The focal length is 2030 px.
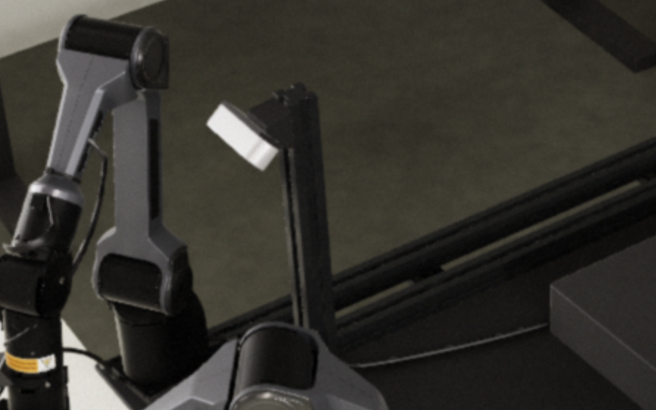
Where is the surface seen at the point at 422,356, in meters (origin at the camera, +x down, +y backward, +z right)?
(0.172, -2.328, 0.108)

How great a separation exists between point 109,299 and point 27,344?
237 millimetres

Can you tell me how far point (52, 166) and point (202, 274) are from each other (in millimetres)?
1717

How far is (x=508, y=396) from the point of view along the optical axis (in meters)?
2.27

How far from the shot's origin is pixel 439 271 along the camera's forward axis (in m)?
2.47

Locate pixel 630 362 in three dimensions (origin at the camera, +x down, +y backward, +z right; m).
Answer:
(0.170, -2.223, 0.327)

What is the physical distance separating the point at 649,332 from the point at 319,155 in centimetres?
54.8

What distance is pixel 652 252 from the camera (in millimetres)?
2352

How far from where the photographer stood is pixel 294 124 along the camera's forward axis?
182.7cm

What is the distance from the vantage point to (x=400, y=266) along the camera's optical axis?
8.011ft

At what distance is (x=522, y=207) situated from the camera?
8.255ft

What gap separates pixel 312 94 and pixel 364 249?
1912mm

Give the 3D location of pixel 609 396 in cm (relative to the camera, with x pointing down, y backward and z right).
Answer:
(21.0, -225.9, 30.9)

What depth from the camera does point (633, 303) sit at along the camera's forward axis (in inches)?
89.67

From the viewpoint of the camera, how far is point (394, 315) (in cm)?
236.8

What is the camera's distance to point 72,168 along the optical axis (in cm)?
198.5
